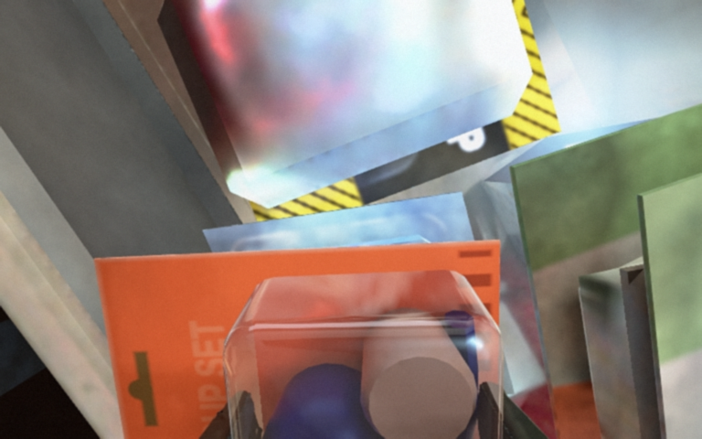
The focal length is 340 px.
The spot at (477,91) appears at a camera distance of 8 centimeters.
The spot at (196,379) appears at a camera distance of 11 centimeters.
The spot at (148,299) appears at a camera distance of 10 centimeters.
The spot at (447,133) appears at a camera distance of 9 centimeters.
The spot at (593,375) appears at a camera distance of 12 centimeters.
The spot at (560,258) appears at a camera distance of 13 centimeters.
